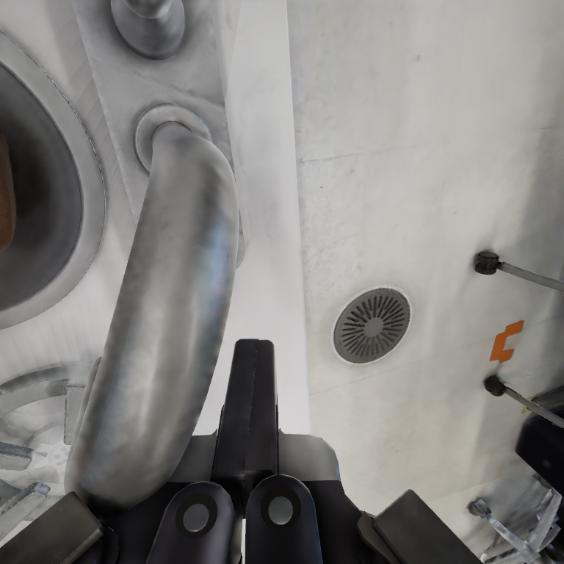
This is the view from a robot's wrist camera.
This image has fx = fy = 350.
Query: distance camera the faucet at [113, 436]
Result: Its depth is about 5cm.
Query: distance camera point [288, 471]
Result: Its depth is about 7cm.
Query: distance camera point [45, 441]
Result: Its depth is about 22cm.
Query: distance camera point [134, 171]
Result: Its depth is about 17cm.
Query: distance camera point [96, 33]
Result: Its depth is about 15cm.
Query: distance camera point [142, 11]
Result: Its depth is about 11cm.
